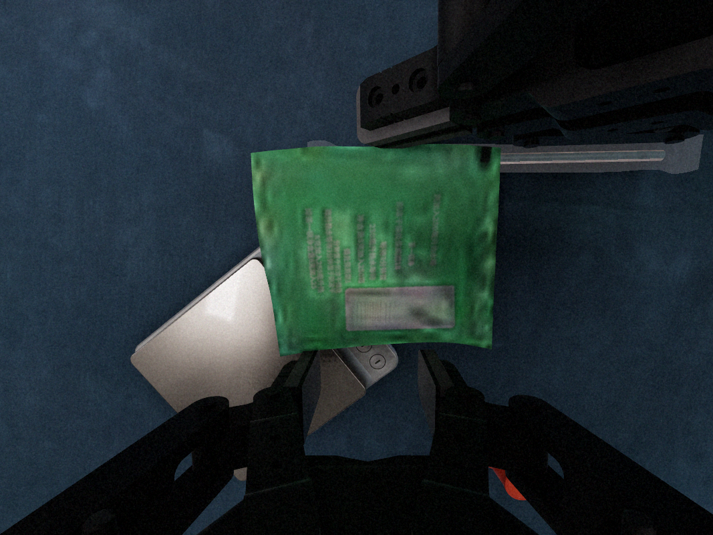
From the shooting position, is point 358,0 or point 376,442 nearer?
point 358,0

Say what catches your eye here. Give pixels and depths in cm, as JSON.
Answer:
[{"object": "green packet", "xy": [419, 237], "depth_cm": 13.2}]

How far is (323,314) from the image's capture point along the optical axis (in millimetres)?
141

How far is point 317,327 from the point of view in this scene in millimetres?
143

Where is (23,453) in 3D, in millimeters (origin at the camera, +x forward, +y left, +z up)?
(222, 218, -122)

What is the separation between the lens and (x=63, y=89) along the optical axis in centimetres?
18.6

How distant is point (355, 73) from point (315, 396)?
16.5 cm

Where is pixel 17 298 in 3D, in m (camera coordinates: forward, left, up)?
(0.206, 0.206, -0.019)

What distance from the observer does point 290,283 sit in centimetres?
13.7

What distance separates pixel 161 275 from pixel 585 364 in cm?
26.1

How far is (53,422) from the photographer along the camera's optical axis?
8.56 inches

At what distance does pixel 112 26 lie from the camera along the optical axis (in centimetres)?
18.0

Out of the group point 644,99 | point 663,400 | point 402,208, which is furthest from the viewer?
point 663,400

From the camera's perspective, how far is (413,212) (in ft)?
0.423

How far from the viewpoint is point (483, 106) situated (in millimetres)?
82

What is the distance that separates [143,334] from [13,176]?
11.5 centimetres

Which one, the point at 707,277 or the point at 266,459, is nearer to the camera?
the point at 266,459

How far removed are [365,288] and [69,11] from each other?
219 millimetres
